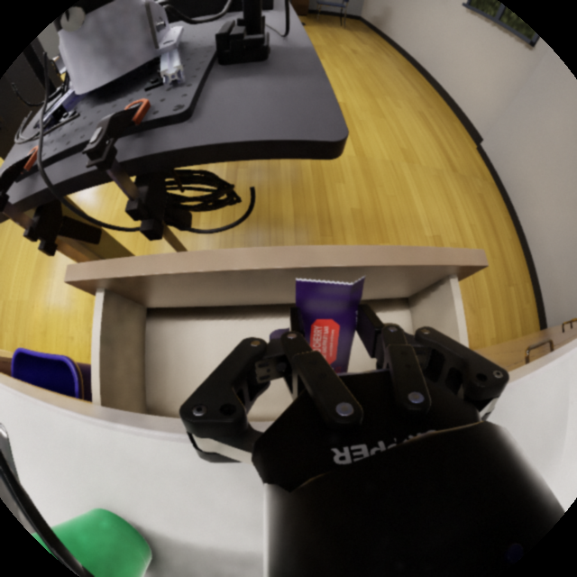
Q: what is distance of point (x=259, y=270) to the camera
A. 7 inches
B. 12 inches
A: A
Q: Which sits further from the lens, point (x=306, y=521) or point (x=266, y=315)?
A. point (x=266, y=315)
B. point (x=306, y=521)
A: A
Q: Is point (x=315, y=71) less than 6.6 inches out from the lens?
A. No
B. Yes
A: A
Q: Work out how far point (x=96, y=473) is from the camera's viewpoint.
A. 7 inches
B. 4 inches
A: B
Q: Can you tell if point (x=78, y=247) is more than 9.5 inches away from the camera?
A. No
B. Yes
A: B
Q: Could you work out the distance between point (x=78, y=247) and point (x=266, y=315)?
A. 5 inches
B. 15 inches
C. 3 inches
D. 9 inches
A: B
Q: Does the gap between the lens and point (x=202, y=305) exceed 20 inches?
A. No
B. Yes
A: A
